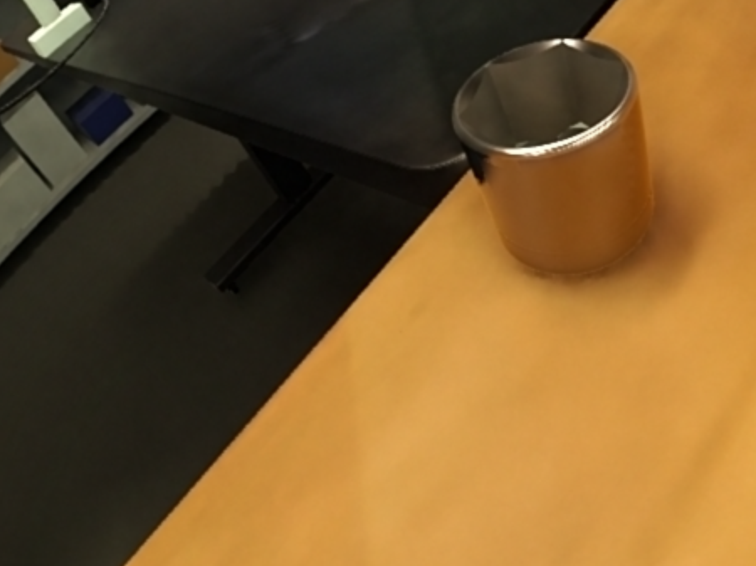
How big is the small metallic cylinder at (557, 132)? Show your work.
Real size: about 3.7 cm
Edges: (522, 46), (612, 263)
Apparent size = sqrt((612 - 522)^2 + (263 - 46)^2) = 235 px
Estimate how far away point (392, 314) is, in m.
0.100
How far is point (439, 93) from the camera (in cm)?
20.5
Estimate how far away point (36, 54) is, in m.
0.598
